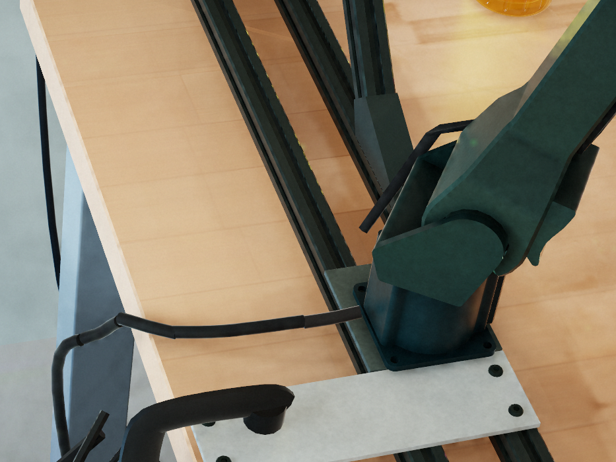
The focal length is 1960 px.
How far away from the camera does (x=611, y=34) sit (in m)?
0.913

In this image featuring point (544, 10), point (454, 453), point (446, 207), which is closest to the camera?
point (446, 207)

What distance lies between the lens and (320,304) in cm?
113.1

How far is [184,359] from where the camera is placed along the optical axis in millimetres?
1087

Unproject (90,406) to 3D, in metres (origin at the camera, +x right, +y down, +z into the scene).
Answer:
(-0.174, 0.140, 1.566)

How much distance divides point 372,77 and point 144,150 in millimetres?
148

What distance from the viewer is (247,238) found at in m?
1.162

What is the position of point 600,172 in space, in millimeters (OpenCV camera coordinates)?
(185, -37, 1245)

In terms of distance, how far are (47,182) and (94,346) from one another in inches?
18.35

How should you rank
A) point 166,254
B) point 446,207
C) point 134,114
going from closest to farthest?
point 446,207 < point 166,254 < point 134,114

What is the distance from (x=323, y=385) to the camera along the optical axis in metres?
1.055

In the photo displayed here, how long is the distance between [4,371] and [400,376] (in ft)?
3.455

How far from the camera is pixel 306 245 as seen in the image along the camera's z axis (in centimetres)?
115.4

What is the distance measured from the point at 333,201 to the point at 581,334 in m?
0.172

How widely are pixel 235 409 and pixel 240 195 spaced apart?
0.211 meters

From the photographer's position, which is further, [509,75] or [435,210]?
[509,75]

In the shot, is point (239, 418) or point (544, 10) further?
point (544, 10)

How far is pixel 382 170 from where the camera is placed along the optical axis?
3.847 ft

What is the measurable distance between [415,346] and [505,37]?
1.096 feet

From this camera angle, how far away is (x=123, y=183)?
118.3cm

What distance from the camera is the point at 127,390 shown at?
1.567 meters

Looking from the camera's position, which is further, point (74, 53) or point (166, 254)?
point (74, 53)

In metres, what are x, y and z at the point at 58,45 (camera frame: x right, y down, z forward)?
(-0.161, -0.119, 1.267)
